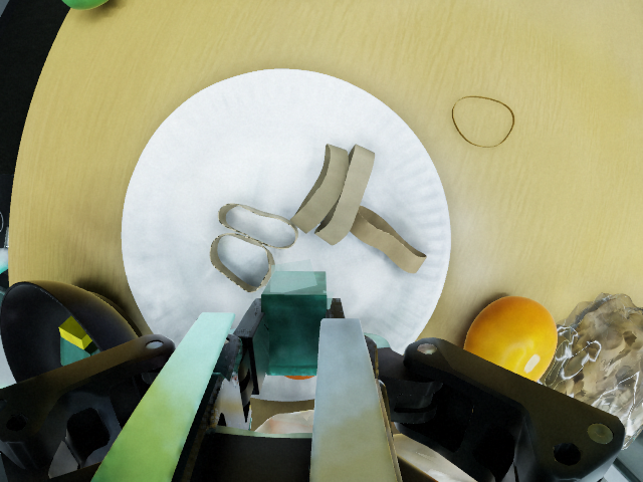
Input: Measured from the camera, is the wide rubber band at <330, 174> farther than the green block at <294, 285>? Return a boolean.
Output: True
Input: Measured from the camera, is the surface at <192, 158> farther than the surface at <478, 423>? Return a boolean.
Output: True
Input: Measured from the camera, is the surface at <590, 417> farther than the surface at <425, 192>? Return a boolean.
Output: False
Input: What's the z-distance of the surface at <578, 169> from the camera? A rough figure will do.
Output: 19 cm.
